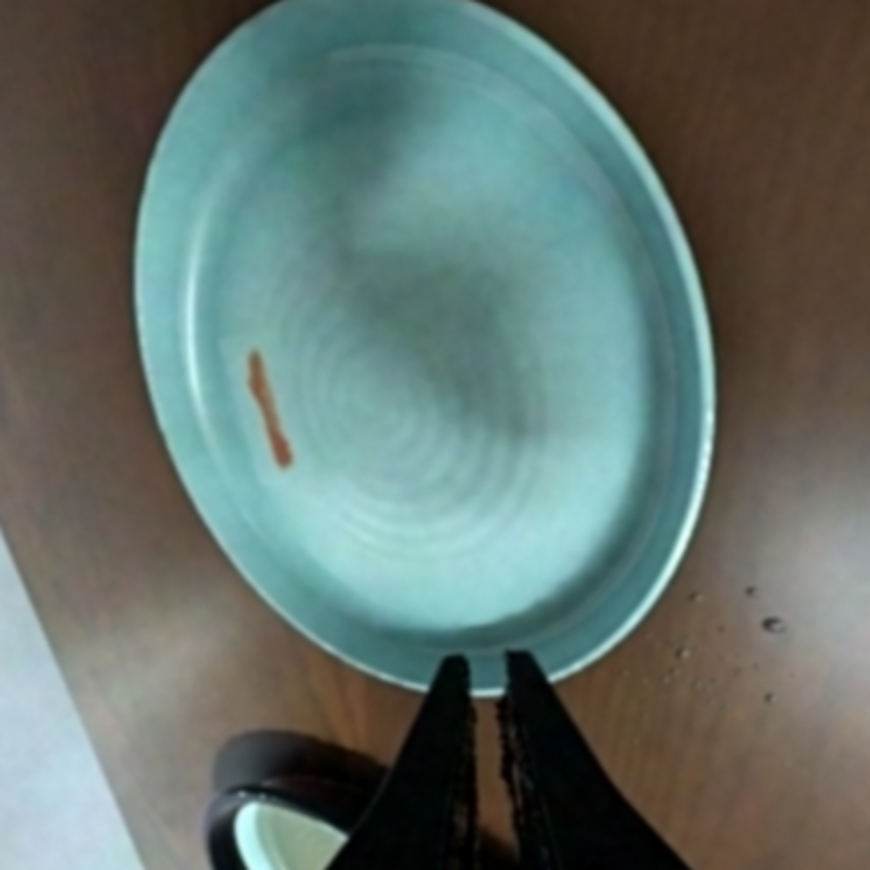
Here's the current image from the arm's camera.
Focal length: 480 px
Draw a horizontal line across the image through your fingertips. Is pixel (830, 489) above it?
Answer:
Yes.
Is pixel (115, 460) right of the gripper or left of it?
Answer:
Relative to the end effector, pixel (115, 460) falls on the left.
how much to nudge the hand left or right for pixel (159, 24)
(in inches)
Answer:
Measured left/right from the fingertips, pixel (159, 24) sits 3.7in to the left.
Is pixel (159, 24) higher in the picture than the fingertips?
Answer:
Yes.
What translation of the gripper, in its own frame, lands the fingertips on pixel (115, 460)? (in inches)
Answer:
The fingertips will meet pixel (115, 460) after a gripper-frame move of 7.3in to the left, 1.1in down and 6.6in forward.
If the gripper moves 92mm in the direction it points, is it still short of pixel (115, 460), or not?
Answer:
Yes
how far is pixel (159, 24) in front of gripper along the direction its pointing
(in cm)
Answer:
Looking down the gripper's axis, the fingertips are behind pixel (159, 24) by 12.3cm.
